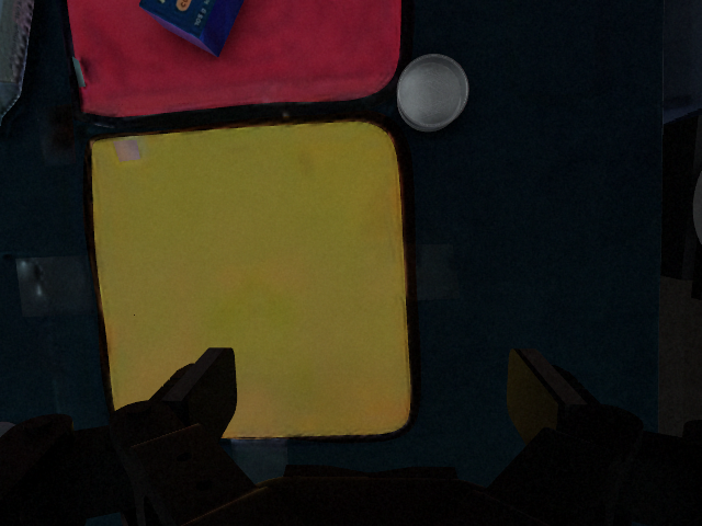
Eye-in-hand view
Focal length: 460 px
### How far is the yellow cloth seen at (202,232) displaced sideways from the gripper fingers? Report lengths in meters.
Left by 0.152 m.

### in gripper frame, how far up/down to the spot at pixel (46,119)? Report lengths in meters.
Up by 0.109 m.

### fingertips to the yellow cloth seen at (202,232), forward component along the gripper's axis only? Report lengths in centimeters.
Roughly 27.0 cm.

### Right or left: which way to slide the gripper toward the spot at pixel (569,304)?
Right.

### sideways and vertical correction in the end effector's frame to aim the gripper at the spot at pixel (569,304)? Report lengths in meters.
Right by 0.177 m, down by 0.052 m.

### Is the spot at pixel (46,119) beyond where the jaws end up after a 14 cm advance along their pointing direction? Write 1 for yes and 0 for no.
1

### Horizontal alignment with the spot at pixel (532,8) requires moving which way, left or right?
Right.

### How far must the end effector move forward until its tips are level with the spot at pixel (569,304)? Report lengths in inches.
Roughly 10.3 in.

